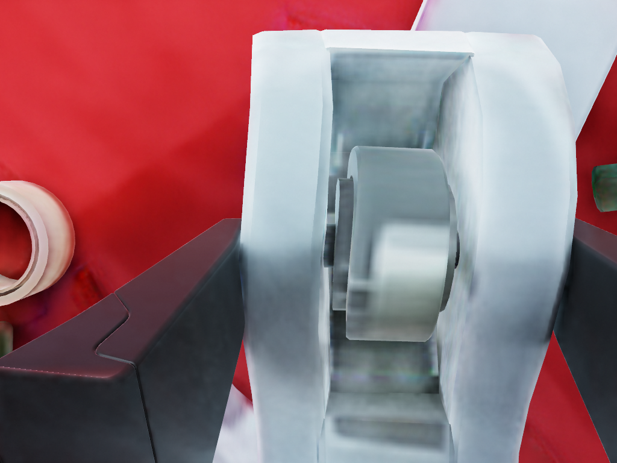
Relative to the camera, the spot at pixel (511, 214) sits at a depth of 9.3 cm.
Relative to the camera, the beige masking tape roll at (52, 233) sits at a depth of 18.3 cm.
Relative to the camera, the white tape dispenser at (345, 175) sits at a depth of 12.7 cm.
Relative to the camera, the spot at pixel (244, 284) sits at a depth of 10.2 cm.
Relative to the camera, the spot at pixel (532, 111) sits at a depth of 9.3 cm.
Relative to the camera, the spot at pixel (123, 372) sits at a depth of 6.0 cm.
